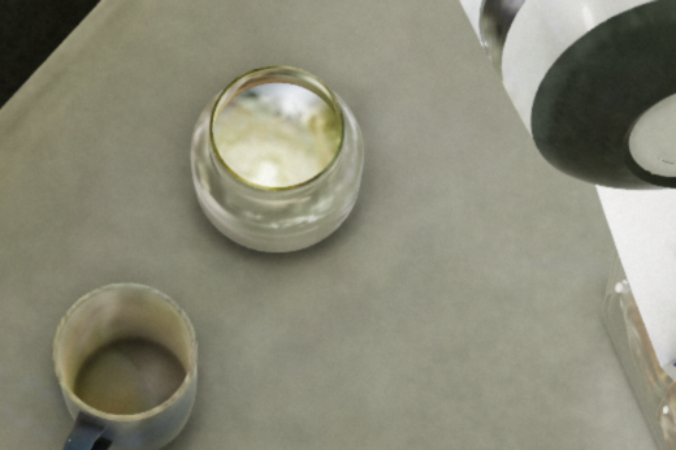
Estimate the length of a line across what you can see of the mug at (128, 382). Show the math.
Actual span ≈ 5.9 cm
Edges: (61, 385), (197, 379)
Apparent span = √((197 - 61)² + (385 - 379)²) = 136 px
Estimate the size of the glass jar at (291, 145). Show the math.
Actual span ≈ 8.3 cm
Edges: (213, 224), (340, 97)
Apparent span = √((340 - 213)² + (224 - 97)²) = 180 px
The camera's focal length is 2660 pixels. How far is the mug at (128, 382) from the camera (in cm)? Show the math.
Depth = focal length · actual span / apparent span = 2660 · 5.9 / 136 = 115.4 cm
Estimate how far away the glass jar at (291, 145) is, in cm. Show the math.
Depth = focal length · actual span / apparent span = 2660 · 8.3 / 180 = 122.7 cm
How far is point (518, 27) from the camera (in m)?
0.845
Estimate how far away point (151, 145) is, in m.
1.231
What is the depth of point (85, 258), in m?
1.213
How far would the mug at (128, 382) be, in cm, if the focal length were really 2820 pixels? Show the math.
Depth = focal length · actual span / apparent span = 2820 · 5.9 / 136 = 122.3 cm
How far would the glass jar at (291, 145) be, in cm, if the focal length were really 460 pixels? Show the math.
Depth = focal length · actual span / apparent span = 460 · 8.3 / 180 = 21.2 cm
